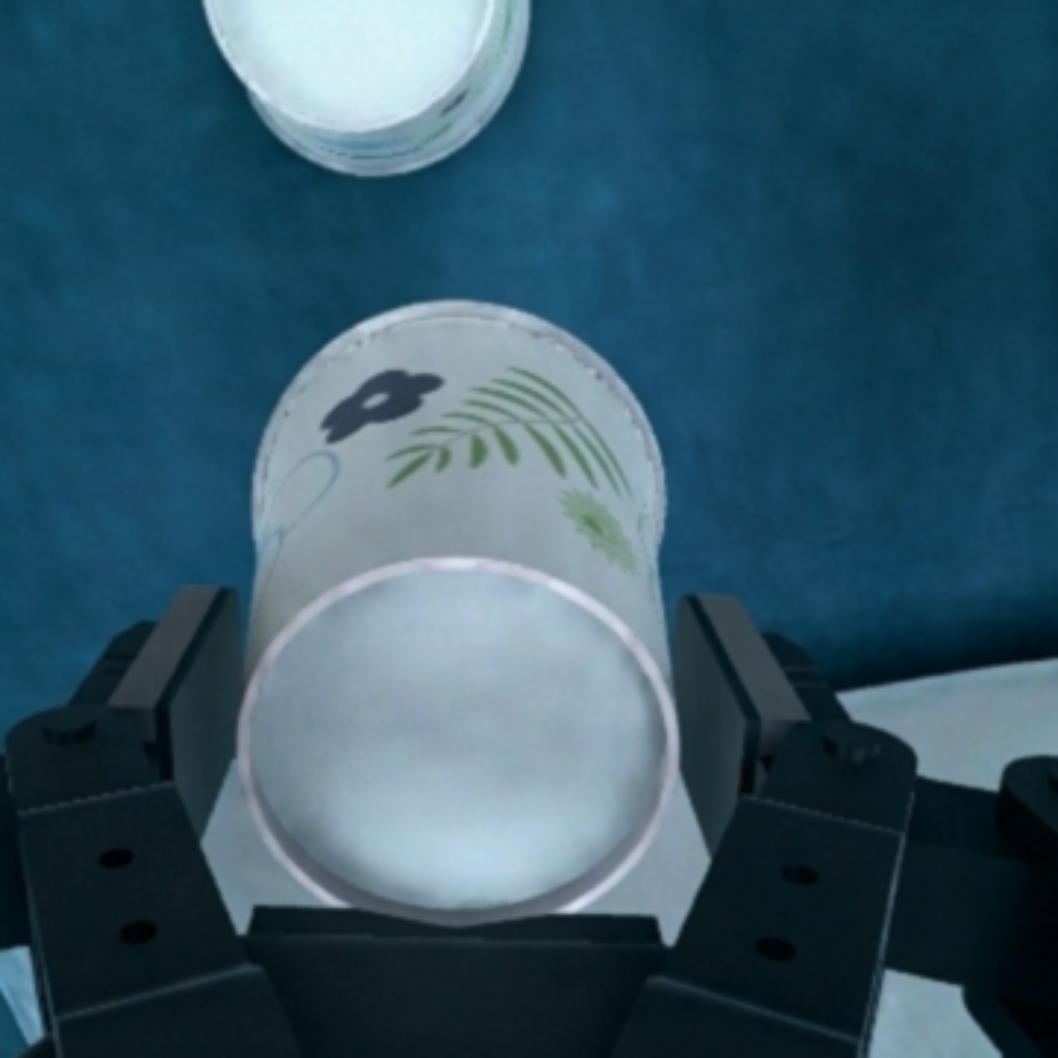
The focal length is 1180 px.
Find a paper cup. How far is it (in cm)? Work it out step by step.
Location: (442, 742)
Endpoints: (249, 612), (664, 612)
Size in the image = 664 - 249 = 415 px
Physical size ~ 4.9 cm
Distance from the camera = focal length * physical size / size in the image = 1180 * 4.9 / 415 = 13.9 cm
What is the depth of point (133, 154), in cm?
29.6
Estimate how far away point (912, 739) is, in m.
0.303
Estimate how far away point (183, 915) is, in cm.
7.9
